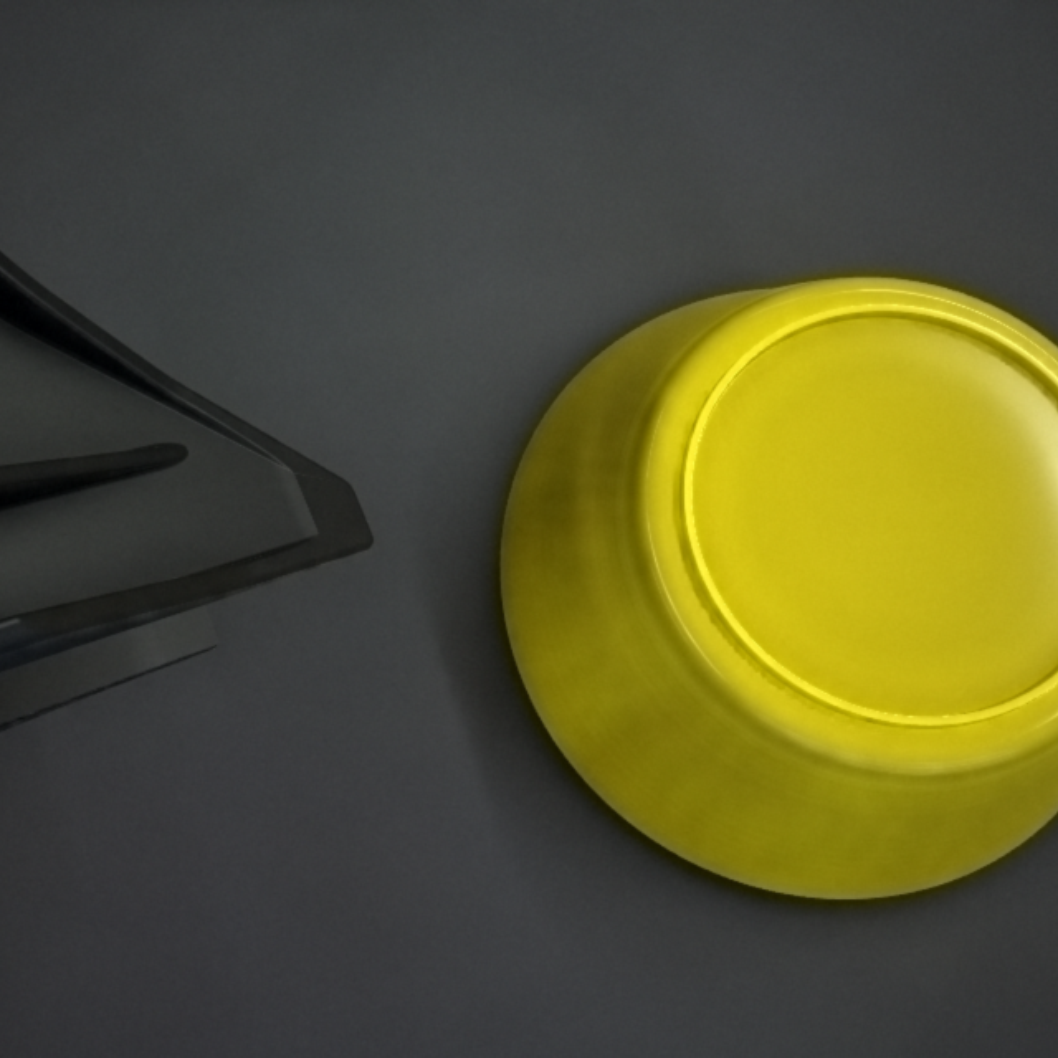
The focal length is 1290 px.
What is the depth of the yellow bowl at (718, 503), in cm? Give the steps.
Real size ≈ 15.8 cm
Edge pixels: (829, 279), (829, 898)
Size in pixels = 898 - 279 = 619 px
Depth = focal length * real size / size in pixels = 1290 * 15.8 / 619 = 32.9 cm
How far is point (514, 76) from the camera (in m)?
0.410
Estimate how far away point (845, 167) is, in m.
0.411
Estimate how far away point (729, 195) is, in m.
0.405
